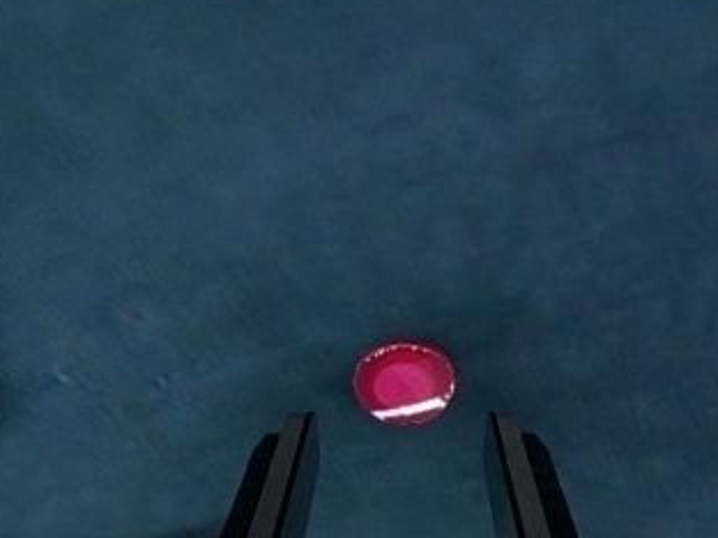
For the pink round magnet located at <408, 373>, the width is 3 cm.
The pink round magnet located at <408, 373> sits 13 cm from the camera.
